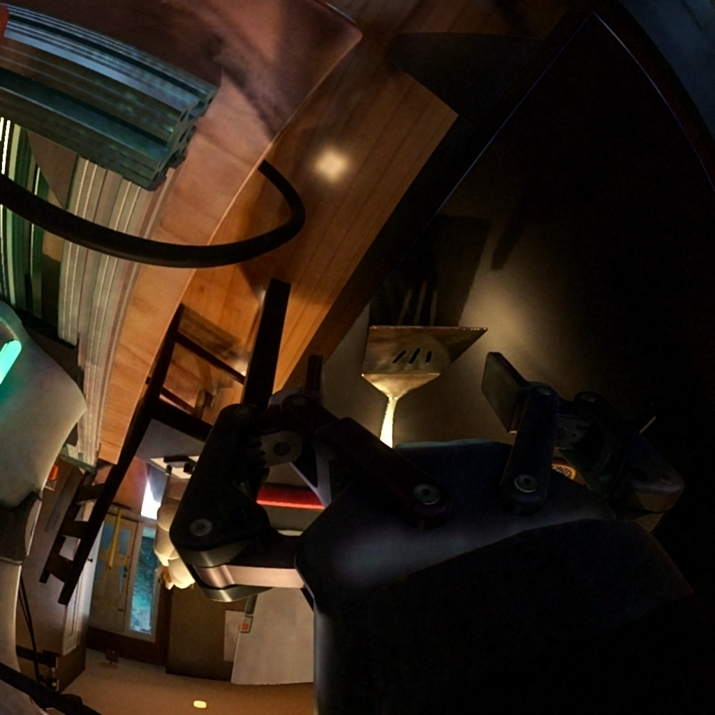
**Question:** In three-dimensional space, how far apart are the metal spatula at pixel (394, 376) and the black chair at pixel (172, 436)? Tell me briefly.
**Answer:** It's about 103.1 centimeters.

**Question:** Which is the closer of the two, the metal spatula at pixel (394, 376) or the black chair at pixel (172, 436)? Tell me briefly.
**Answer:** The metal spatula is nearer the lens.

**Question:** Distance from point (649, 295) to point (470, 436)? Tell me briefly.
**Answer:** Just about 20.8 centimeters.

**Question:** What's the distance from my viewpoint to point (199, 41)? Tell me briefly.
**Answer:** About 9.2 centimeters from the camera.

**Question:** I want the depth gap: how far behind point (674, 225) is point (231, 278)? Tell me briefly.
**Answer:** Around 97.0 centimeters, I think.

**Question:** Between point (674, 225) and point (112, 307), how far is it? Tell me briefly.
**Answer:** It's about 31.5 centimeters.

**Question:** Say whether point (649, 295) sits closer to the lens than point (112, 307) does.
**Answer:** No

